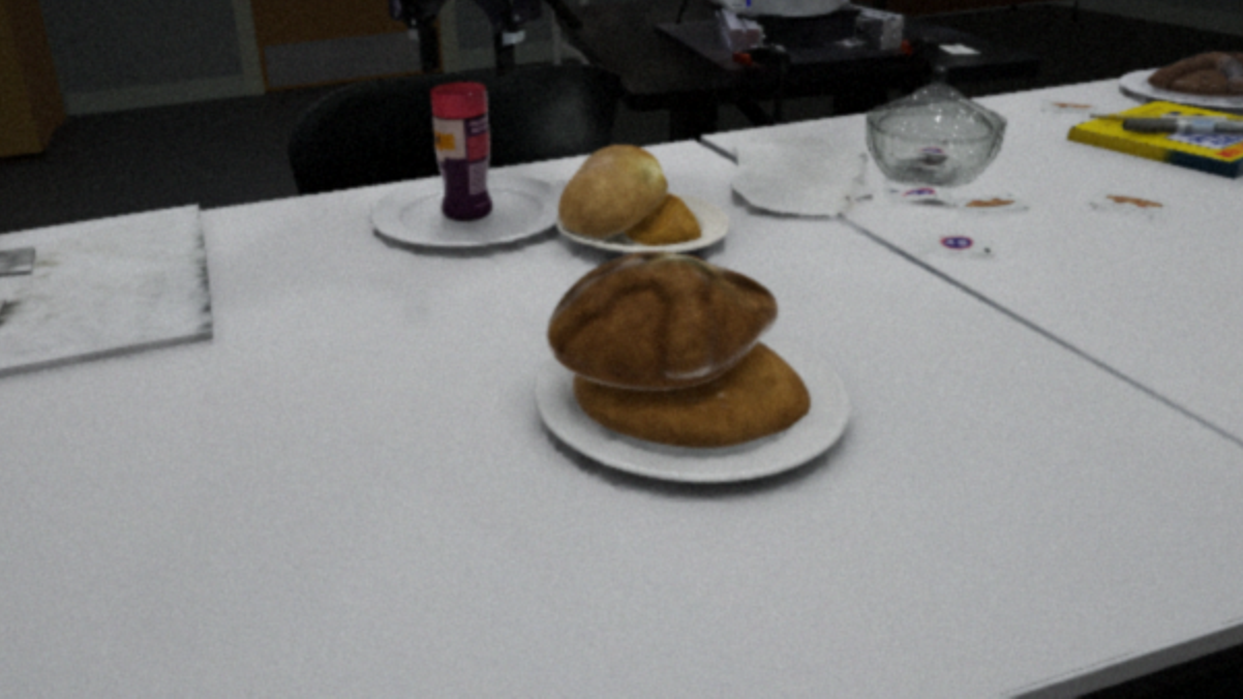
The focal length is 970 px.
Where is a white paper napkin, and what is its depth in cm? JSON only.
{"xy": [801, 164], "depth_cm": 99.7}
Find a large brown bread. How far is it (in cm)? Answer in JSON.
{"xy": [706, 313], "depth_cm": 52.4}
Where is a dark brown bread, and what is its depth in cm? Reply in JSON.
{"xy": [1186, 79], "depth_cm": 115.2}
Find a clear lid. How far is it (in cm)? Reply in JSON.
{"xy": [968, 118], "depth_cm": 89.6}
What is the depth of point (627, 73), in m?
1.396
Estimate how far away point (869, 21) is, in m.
1.402
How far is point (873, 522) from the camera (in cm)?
49.0
